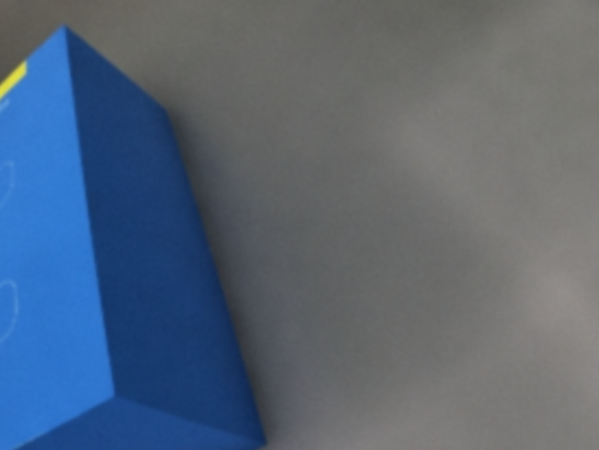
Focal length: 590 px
From where the picture was taken, the surface at (36, 301) is about 184 mm away.
The blue carton at pixel (71, 216) and the surface at (130, 229) sit about 25 mm from each other.
The range from the camera to the blue carton at pixel (71, 216) is 195 mm.
The distance between the lens and the surface at (341, 176) is 258 mm.
The surface at (374, 220) is at a depth of 240 mm.
From the viewpoint of this photo, the surface at (235, 34) is 343 mm away.
The surface at (358, 119) has a depth from the camera of 268 mm.
In camera coordinates, the surface at (130, 229) has a depth of 213 mm.
